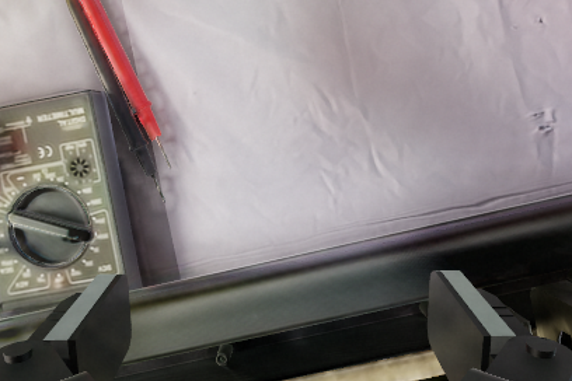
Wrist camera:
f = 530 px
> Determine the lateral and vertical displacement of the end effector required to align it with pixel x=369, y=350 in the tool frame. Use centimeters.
Right: 3.8 centimeters, then down: 5.4 centimeters
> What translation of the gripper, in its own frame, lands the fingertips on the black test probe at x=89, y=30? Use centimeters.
Left: 9.0 centimeters, then up: 7.9 centimeters, then forward: 12.2 centimeters
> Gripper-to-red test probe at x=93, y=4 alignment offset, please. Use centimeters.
Left: 8.8 centimeters, then up: 9.1 centimeters
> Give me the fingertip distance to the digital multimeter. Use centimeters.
14.6 centimeters
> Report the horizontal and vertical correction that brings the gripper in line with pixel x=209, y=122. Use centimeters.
Left: 3.4 centimeters, then up: 3.6 centimeters
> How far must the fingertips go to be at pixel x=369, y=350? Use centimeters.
9.0 centimeters
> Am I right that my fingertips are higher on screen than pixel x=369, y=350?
Yes
